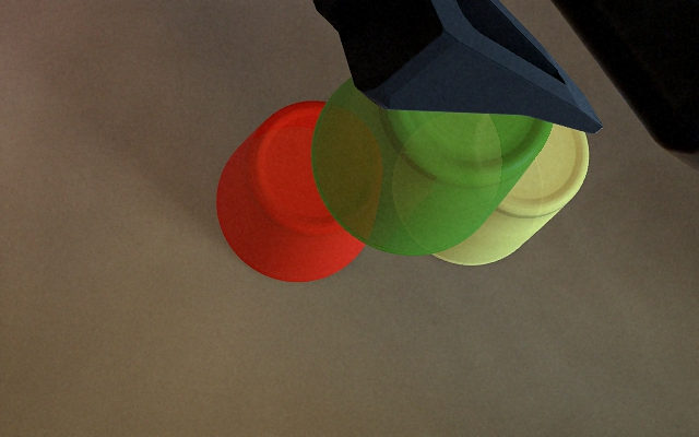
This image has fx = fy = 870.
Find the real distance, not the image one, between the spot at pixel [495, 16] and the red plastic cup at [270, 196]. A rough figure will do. about 6 in
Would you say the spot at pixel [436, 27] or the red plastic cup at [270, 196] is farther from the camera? the red plastic cup at [270, 196]
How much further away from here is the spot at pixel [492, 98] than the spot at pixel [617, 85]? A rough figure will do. about 4 in
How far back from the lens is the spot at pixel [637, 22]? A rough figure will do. about 3 in
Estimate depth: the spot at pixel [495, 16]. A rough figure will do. about 8 in
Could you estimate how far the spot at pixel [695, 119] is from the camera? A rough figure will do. about 3 in
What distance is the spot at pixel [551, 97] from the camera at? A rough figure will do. about 7 in
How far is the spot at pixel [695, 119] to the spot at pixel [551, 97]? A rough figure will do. about 5 in
